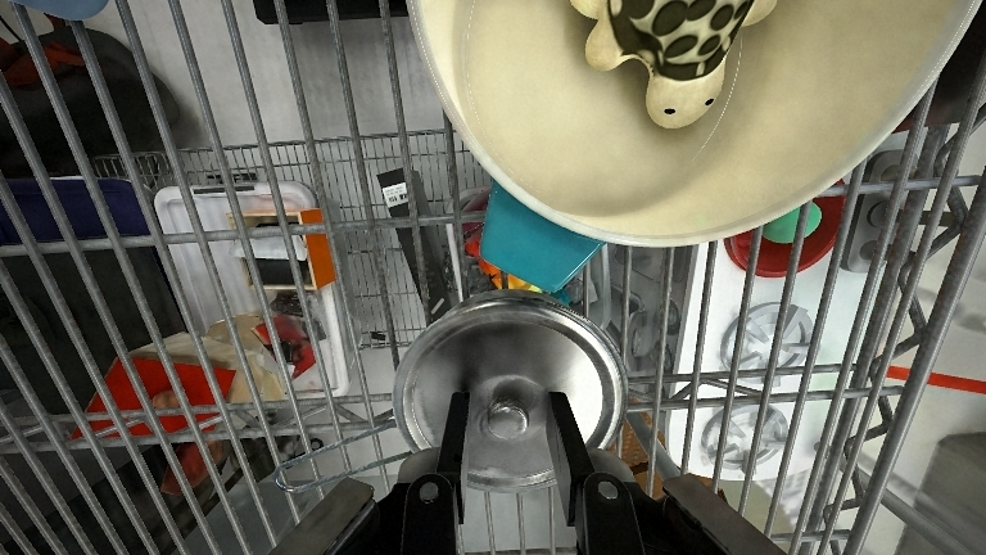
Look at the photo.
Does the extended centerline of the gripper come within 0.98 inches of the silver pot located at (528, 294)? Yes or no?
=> no
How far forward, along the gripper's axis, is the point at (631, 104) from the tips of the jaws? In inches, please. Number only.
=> 1.2
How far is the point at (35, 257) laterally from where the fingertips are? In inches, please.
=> 8.7 left
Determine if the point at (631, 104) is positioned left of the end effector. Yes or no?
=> no
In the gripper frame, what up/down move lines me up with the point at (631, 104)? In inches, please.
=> 4.8 up
